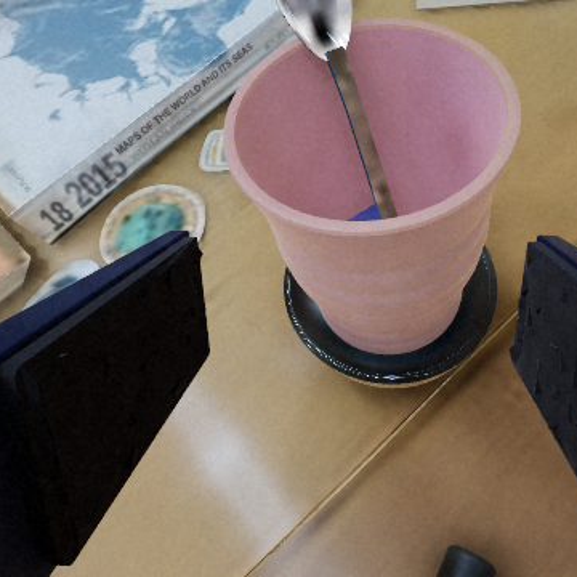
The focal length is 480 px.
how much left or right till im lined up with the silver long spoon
Around 13 millimeters left.

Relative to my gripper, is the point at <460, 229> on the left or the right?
Right, no doubt.

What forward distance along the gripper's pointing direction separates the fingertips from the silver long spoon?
About 75 millimeters along the axis.

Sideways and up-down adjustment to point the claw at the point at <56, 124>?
Jog 185 millimeters left and 27 millimeters up.

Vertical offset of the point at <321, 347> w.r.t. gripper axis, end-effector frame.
Shift 54 millimeters down to line up.

